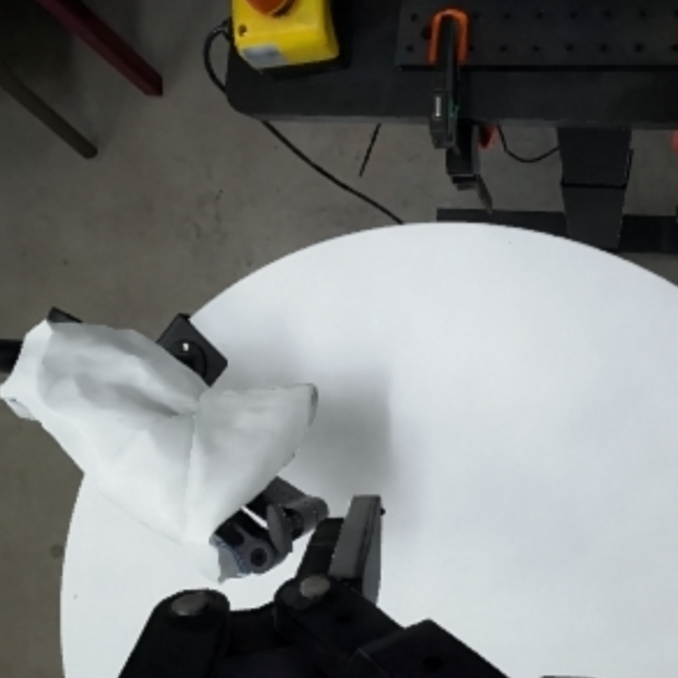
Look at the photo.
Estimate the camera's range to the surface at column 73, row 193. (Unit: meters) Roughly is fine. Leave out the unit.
1.74
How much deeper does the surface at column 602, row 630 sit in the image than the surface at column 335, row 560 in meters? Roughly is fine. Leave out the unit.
0.50
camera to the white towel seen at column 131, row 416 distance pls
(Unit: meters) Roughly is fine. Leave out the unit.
0.52
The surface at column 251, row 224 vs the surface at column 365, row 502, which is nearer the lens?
surface at column 365, row 502
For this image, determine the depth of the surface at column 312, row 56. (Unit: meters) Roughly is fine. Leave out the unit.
0.57
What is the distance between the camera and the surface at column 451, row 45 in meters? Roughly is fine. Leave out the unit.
0.53
